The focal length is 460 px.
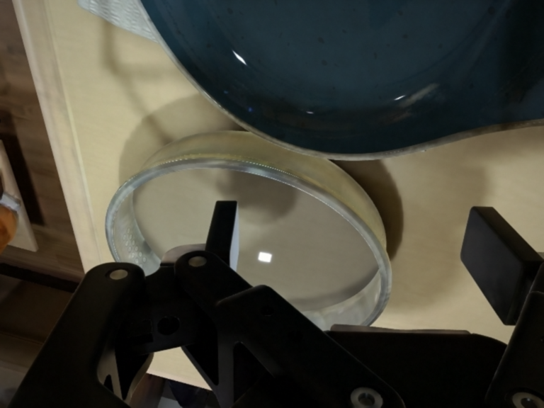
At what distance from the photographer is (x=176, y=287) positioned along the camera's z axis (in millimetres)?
114

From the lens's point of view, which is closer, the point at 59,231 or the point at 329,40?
the point at 329,40

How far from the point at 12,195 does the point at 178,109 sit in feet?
4.58

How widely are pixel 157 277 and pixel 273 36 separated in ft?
0.47

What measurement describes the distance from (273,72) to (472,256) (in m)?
0.13

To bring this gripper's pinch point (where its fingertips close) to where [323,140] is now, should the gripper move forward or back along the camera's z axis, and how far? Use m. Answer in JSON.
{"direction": "forward", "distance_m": 0.054}

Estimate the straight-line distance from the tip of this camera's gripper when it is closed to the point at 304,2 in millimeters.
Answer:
99

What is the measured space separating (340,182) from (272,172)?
48 millimetres

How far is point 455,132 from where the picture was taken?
0.19m

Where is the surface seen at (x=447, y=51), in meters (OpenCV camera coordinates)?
(0.073, -0.063, 0.191)

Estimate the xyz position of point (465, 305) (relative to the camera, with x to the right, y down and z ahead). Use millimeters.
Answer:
(150, 79, 357)

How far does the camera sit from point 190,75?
0.22 metres

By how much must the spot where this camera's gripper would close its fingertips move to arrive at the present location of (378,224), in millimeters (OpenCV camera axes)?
(42, 9, 131)

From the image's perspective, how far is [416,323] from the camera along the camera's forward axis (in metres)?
0.39

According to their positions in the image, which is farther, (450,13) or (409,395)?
(450,13)

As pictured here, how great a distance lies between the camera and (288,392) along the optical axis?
0.08m

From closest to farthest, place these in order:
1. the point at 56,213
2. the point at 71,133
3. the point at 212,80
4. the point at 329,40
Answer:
the point at 329,40 → the point at 212,80 → the point at 71,133 → the point at 56,213

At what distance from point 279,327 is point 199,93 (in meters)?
0.21

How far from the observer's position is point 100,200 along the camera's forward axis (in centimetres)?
36.2

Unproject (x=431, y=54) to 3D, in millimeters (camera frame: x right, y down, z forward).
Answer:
(67, -63, 194)

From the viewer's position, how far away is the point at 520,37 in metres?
0.17

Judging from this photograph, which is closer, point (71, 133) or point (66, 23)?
point (66, 23)

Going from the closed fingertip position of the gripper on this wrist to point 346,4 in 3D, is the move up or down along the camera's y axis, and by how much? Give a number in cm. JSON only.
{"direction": "up", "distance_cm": 8.9}

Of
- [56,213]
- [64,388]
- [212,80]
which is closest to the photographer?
[64,388]

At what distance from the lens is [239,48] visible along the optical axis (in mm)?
228

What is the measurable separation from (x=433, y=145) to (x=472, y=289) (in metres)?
0.19

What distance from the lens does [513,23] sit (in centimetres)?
16.8
